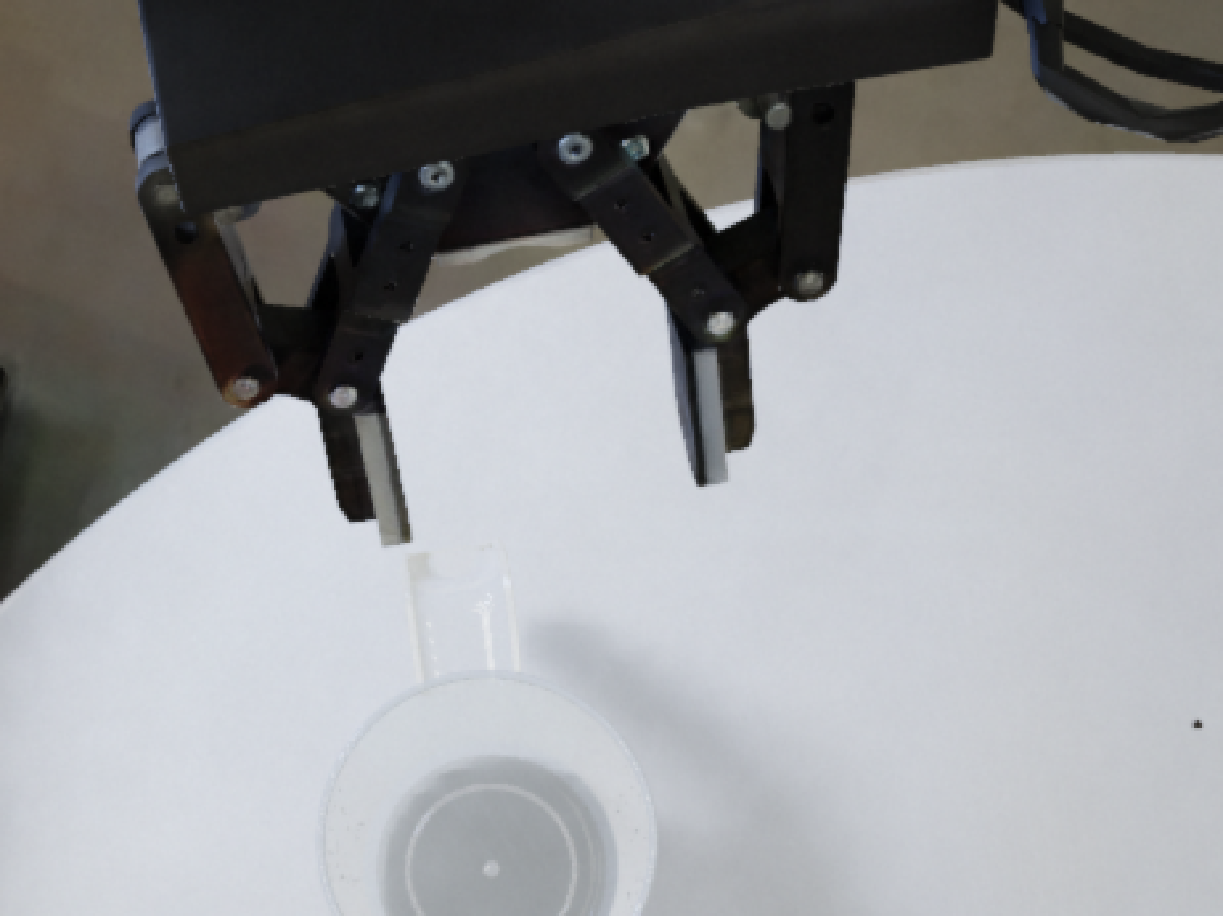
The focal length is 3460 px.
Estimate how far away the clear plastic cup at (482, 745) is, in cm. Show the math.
Actual size: about 7.0 cm
Endpoints: (344, 745), (630, 745)
Size in the image = 630 - 344 = 286 px
Depth = focal length * actual size / size in the image = 3460 * 7.0 / 286 = 84.7 cm
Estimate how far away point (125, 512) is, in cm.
94.7
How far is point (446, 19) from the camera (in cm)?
53.2
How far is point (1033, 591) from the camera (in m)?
0.937
